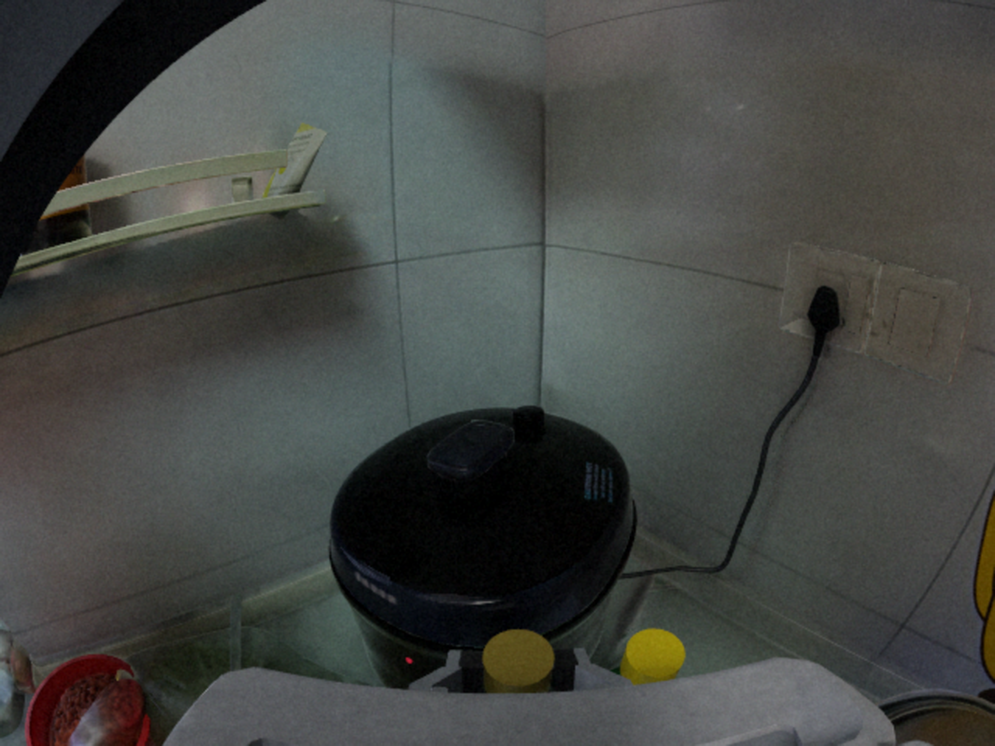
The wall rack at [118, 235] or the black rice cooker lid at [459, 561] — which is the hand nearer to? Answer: the black rice cooker lid
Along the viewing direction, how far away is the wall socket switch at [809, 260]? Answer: 347 millimeters
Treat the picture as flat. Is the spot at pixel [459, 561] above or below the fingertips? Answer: above
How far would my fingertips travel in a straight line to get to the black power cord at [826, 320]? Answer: 364 millimeters
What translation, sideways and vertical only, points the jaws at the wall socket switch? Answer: right 276 millimeters; up 242 millimeters
